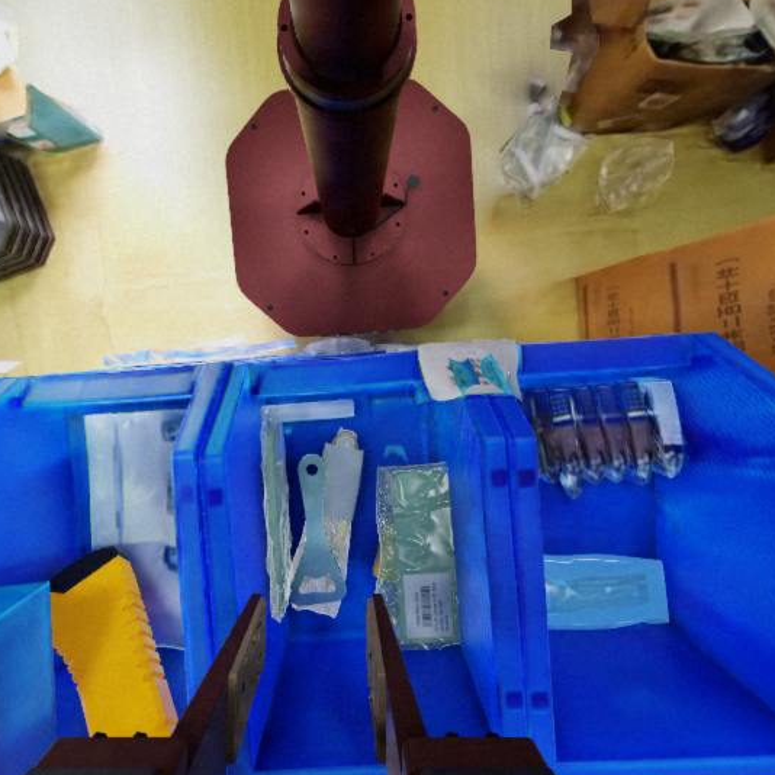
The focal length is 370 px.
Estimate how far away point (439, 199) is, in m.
0.839
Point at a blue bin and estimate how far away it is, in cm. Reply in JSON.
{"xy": [723, 637], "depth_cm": 17.8}
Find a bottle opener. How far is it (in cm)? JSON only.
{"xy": [320, 552], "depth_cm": 21.0}
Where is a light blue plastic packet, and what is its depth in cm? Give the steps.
Pixel: (627, 594)
Edge pixels: (605, 554), (605, 628)
Span in pixels = 628 - 554 = 74 px
Real span ≈ 4.2 cm
Depth = focal length * real span / span in pixels = 370 * 4.2 / 74 = 21.0 cm
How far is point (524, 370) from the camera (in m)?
0.187
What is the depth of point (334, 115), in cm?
38.7
